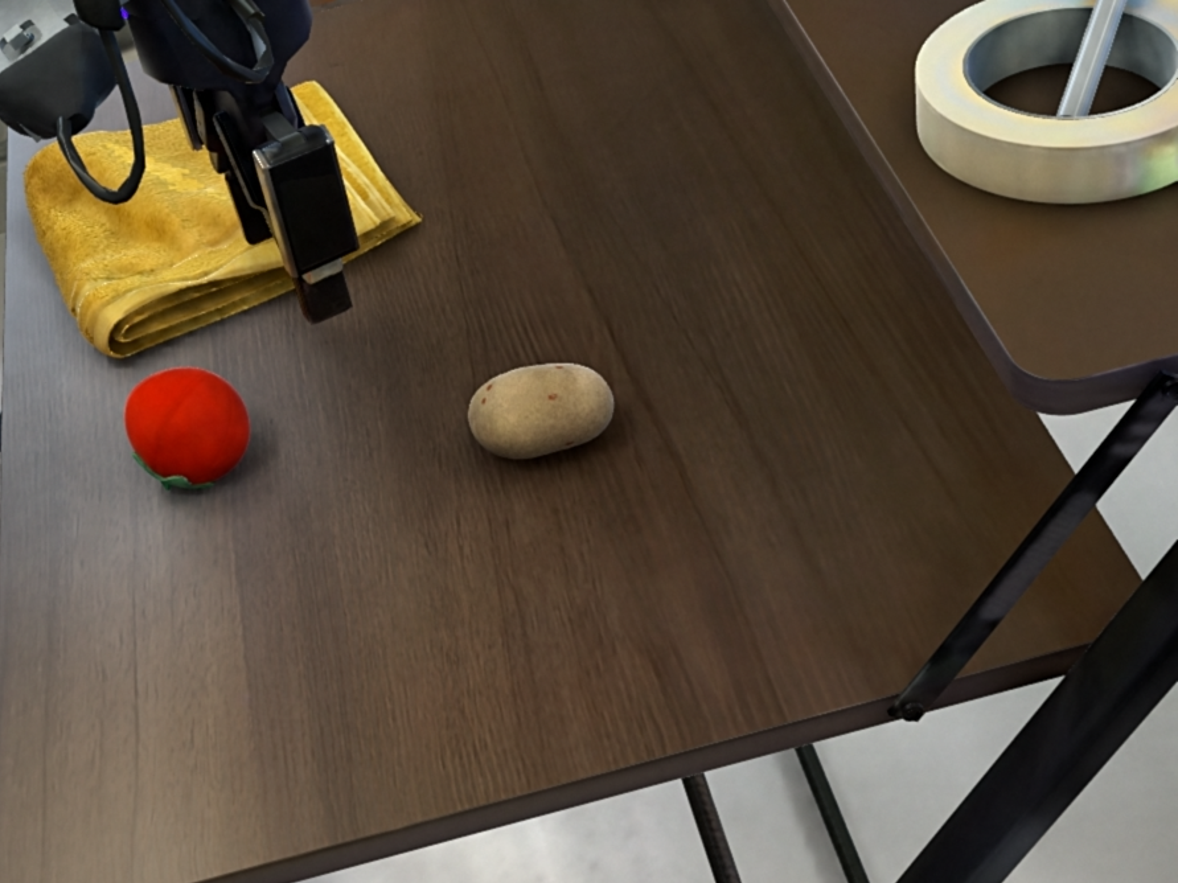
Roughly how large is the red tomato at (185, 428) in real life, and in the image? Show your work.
True span ≈ 5.5 cm
Edges: (125, 431), (249, 425)
Span in pixels = √((249 - 125)² + (431 - 425)²) = 124 px
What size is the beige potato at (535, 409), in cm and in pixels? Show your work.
True span ≈ 6.3 cm
Edges: (470, 427), (610, 390)
Span in pixels = √((610 - 470)² + (427 - 390)²) = 145 px
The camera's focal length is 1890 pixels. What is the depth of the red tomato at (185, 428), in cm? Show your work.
Depth = focal length · true span / span in pixels = 1890 · 5.5 / 124 = 83.8 cm
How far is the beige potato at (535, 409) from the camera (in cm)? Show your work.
Depth = focal length · true span / span in pixels = 1890 · 6.3 / 145 = 82.1 cm
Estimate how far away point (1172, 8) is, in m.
0.711
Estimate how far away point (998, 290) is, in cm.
65.0
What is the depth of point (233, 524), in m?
0.834
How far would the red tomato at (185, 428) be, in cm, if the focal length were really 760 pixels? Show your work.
Depth = focal length · true span / span in pixels = 760 · 5.5 / 124 = 33.7 cm
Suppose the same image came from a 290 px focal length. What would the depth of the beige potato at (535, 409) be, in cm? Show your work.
Depth = focal length · true span / span in pixels = 290 · 6.3 / 145 = 12.6 cm
